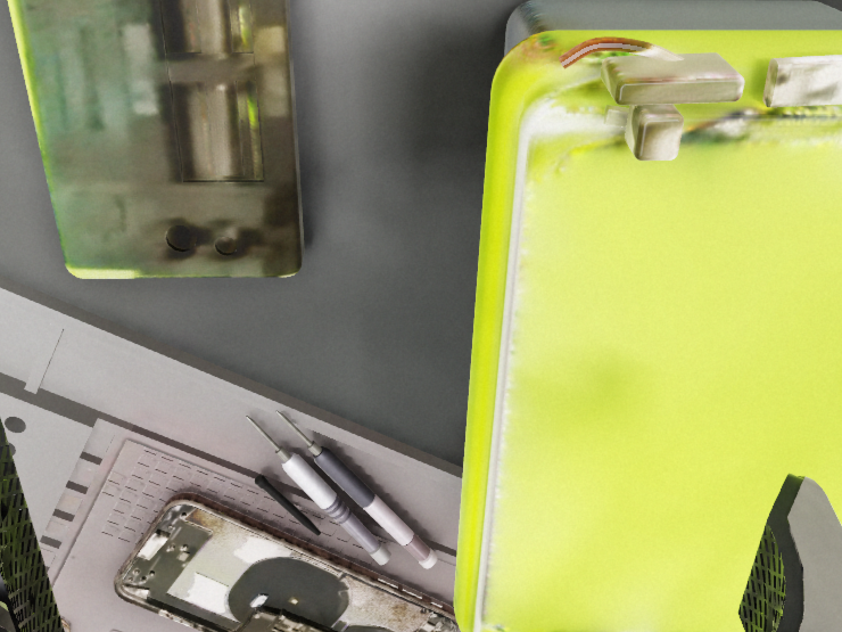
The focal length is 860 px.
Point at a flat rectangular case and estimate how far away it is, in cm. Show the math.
Location: (200, 156)
Opposite edges: (18, 46), (291, 30)
Span in pixels = sqrt((291 - 18)^2 + (46 - 30)^2) = 273 px
Actual span: about 7.9 cm
Distance = focal length * actual span / span in pixels = 860 * 7.9 / 273 = 24.9 cm
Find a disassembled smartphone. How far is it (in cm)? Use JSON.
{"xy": [335, 618], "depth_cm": 38.6}
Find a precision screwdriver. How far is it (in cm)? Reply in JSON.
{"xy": [328, 457], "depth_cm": 33.0}
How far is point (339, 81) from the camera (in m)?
0.269
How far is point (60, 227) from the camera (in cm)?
27.9
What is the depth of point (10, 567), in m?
0.119
